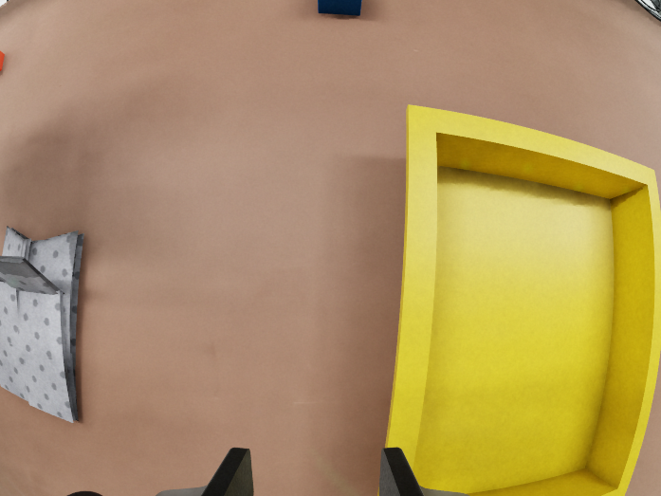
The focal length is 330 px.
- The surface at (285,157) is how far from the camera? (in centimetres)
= 30.6
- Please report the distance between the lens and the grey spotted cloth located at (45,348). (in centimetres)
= 25.3
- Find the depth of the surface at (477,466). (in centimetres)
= 26.3
